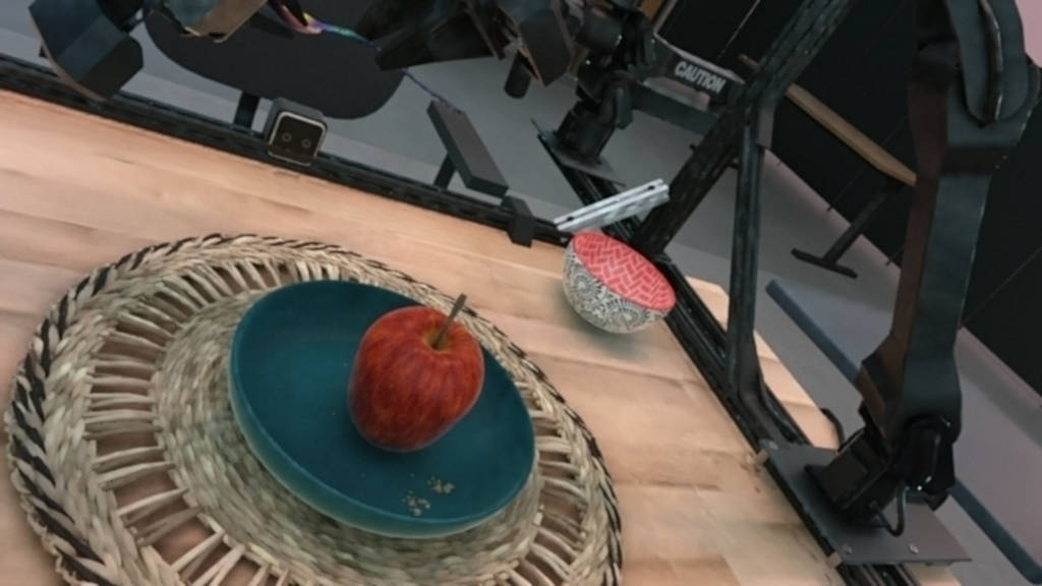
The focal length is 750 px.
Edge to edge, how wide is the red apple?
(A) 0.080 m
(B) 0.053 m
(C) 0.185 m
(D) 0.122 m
(A) 0.080 m
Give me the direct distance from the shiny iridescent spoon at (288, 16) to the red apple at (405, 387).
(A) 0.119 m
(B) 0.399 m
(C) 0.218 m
(C) 0.218 m
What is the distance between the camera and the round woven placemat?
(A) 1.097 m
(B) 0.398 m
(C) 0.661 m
(B) 0.398 m
